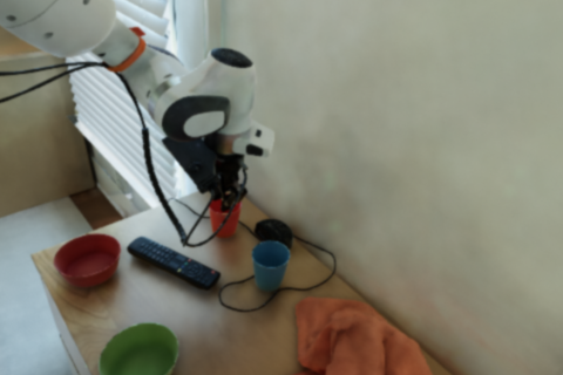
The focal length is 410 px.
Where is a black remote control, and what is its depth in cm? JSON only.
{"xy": [149, 247], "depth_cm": 88.3}
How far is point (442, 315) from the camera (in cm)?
76.8
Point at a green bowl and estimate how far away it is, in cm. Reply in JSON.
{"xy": [136, 355], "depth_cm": 70.7}
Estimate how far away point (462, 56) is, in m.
0.589
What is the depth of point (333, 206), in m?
0.897
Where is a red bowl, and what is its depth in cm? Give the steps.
Pixel: (80, 271)
Endpoints: (53, 260), (119, 260)
Size in pixels = 119 - 53 = 66 px
True size: about 12.6 cm
Distance from the camera = focal length * true size / size in pixels = 410 * 12.6 / 66 = 78.3 cm
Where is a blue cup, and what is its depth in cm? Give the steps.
Pixel: (264, 253)
Endpoints: (270, 241), (270, 291)
Size in pixels = 291 - 241 = 50 px
True size: about 10.2 cm
Distance from the camera = focal length * true size / size in pixels = 410 * 10.2 / 50 = 83.6 cm
